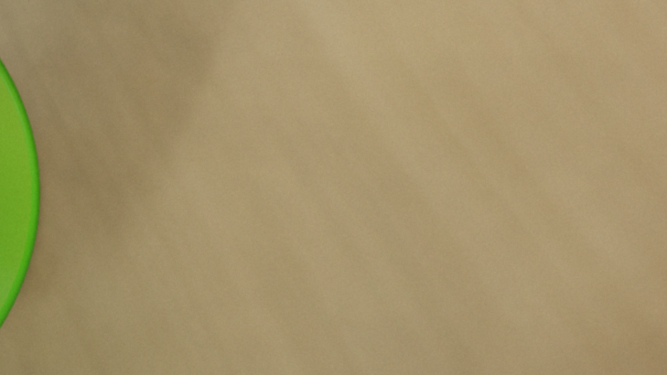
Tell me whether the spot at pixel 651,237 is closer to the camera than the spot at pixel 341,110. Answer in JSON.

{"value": true}

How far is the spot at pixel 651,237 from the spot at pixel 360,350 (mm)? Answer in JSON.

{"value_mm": 42}

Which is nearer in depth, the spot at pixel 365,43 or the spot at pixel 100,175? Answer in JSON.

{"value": "spot at pixel 365,43"}

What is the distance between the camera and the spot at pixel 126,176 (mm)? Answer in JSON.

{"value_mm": 145}

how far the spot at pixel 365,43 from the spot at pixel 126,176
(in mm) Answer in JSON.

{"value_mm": 49}

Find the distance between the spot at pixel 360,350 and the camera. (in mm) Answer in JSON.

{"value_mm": 122}

